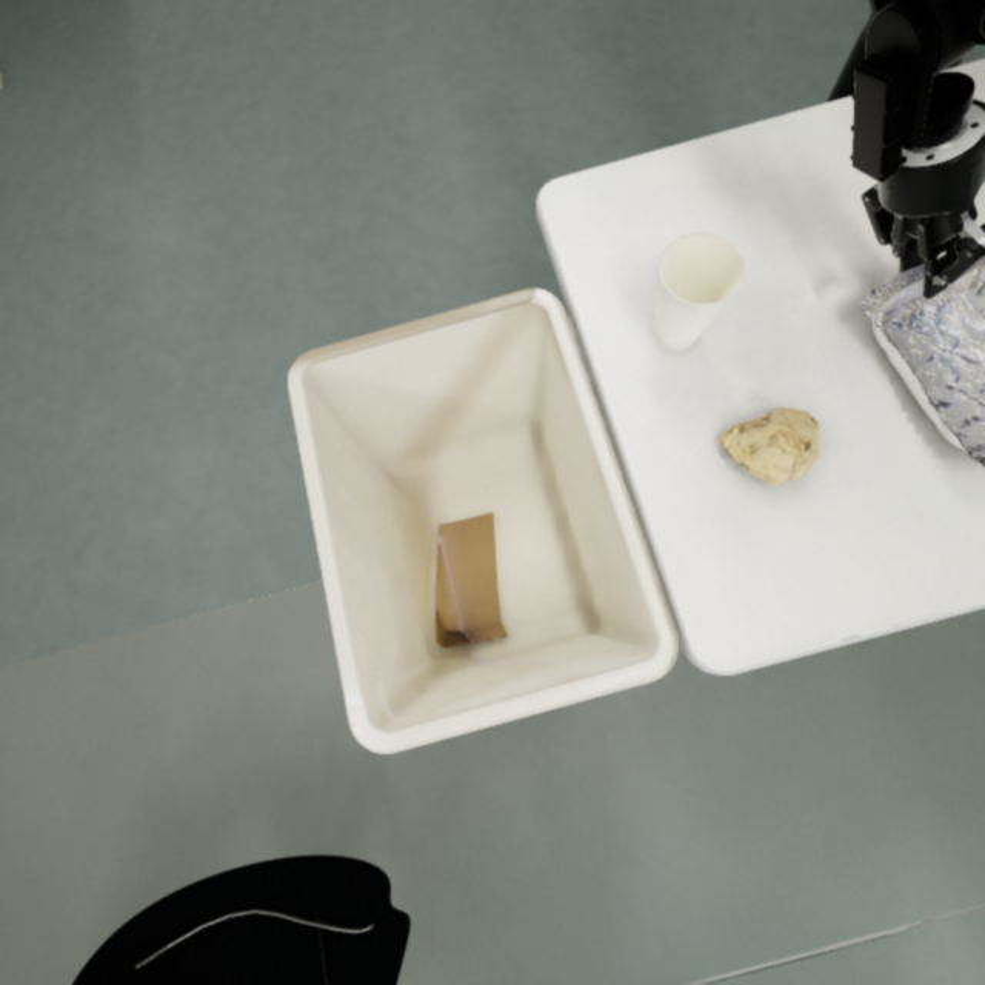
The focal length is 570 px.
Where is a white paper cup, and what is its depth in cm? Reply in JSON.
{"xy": [682, 267], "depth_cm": 57.4}
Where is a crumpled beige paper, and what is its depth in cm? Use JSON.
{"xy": [788, 456], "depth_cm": 54.1}
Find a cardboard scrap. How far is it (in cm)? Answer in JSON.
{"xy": [459, 597], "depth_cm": 88.5}
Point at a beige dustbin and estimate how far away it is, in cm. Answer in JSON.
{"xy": [520, 391], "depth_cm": 82.8}
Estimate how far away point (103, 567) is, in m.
1.42
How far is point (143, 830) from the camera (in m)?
1.25
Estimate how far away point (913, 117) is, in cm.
41.5
